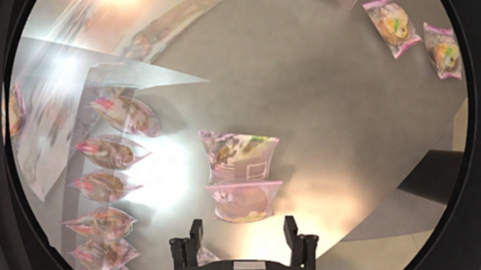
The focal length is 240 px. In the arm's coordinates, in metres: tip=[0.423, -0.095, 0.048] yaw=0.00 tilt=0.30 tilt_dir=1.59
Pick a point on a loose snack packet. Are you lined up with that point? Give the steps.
Loose snack packet: pixel (384, 9)
Where the gripper would land: (242, 213)
Offset right in the image ~ 0.194 m
Offset up in the image ~ 0.251 m
Image right, in the arm's axes = (cos(yaw), sin(yaw)) = (cos(0.00), sin(0.00)) = (1.000, 0.000)
Image up, in the arm's axes = (-sin(yaw), cos(yaw)) = (0.000, 1.000)
Move = offset right * image right + offset up * image up = 0.194 * (1.000, 0.000) + 0.251 * (0.000, 1.000) = (0.194, 0.251) m
Goal = tip + move = (0.423, -0.095) + (0.194, 0.251) = (0.617, 0.156) m
Length of the move = sqrt(0.194**2 + 0.251**2) = 0.317 m
Lined up (within 0.02 m)? 0.317 >= 0.02, so no
